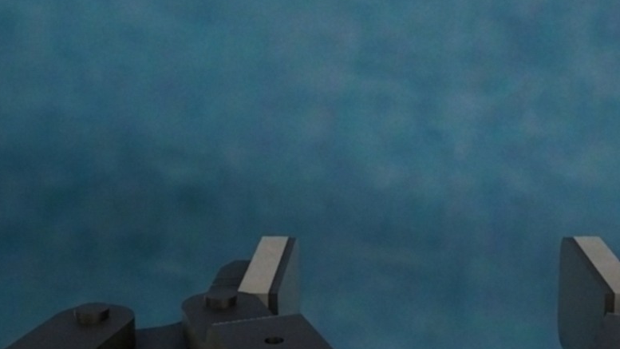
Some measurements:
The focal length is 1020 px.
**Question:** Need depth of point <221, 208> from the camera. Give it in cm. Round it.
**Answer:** approx. 31 cm

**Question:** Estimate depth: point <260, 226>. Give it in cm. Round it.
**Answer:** approx. 31 cm

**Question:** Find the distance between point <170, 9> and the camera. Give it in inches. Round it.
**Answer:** approx. 12 in

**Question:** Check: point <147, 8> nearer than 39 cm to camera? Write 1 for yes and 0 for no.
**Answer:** 1

